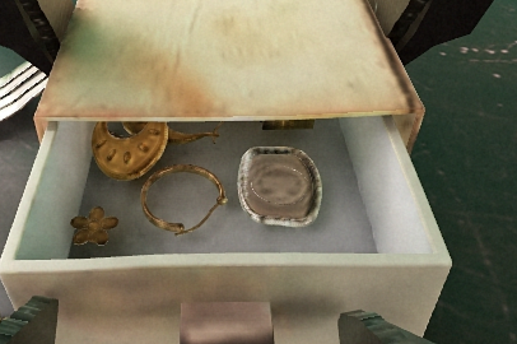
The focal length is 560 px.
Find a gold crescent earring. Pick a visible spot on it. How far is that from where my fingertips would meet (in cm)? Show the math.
Where the fingertips would meet: pixel (199, 328), depth: about 8.6 cm
Gold crescent earring: pixel (122, 162), depth: about 12.3 cm
Ahead = object depth - fingertip depth = 12.3 - 8.6 = 3.7 cm
Right of the fingertips: about -1.7 cm
Down from the fingertips: about -2.2 cm
Total distance = sqrt(ahead^2 + right^2 + down^2) = sqrt(3.7^2 + (-1.7)^2 + (-2.2)^2) = 4.6 cm
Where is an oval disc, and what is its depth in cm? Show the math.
Pixel: (269, 185)
Opposite edges: (238, 187), (322, 187)
Size in the image = 322 - 238 = 84 px
Real size: about 1.8 cm
Depth = focal length * real size / size in the image = 560 * 1.8 / 84 = 12.0 cm
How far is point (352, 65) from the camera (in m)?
0.112
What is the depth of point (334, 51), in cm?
11.6
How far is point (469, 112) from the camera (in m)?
0.182
